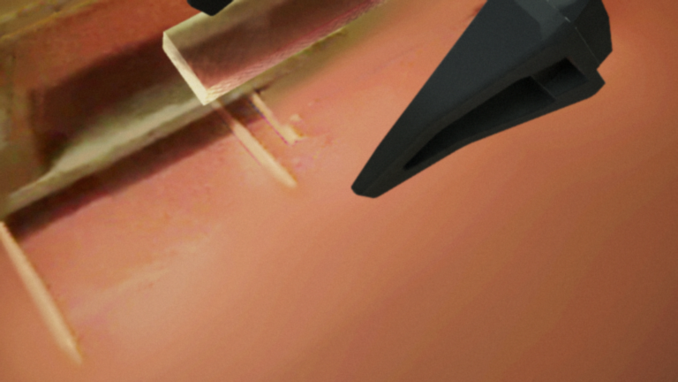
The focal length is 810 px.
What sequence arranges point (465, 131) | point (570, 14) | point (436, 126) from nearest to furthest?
point (570, 14), point (436, 126), point (465, 131)

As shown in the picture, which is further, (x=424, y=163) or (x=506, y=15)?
(x=424, y=163)

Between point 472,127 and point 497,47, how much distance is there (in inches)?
1.82

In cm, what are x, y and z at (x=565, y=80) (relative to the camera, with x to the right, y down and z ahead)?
(6.5, -3.2, 23.4)

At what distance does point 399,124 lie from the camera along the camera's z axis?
0.738ft

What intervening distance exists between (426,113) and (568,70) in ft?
0.155

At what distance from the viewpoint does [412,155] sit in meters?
0.234

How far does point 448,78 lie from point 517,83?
0.043 meters

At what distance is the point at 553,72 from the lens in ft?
0.770

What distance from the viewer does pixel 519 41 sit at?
19.7 centimetres

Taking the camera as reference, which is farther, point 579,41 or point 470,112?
point 470,112

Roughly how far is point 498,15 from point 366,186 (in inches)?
2.53

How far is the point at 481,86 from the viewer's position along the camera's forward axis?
207mm

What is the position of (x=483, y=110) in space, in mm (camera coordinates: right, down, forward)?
(44, -24, 246)

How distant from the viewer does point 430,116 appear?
0.218 m

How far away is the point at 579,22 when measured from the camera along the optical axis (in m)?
0.195

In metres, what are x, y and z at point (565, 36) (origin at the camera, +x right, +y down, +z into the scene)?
(0.054, -0.037, 0.194)

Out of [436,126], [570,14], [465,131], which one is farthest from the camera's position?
[465,131]

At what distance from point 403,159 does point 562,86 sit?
0.051 metres

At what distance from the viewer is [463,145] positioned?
9.86 inches

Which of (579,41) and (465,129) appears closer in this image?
(579,41)

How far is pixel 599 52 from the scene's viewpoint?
22.2 cm
